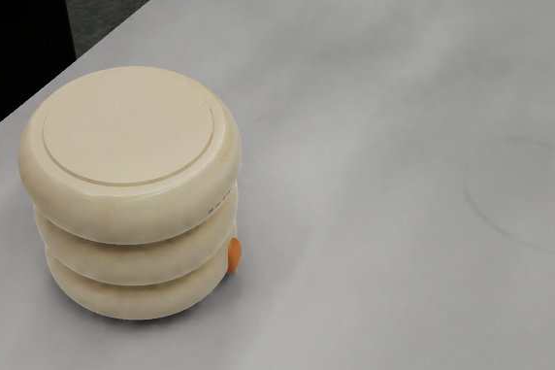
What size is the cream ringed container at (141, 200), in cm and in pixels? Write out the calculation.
Actual size ≈ 12.5 cm
Edge pixels: (129, 66), (131, 319)
Size in pixels = sqrt((131 - 129)^2 + (319 - 66)^2) = 253 px
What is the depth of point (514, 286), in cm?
36.3
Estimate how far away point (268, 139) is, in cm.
43.4
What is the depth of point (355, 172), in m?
0.418
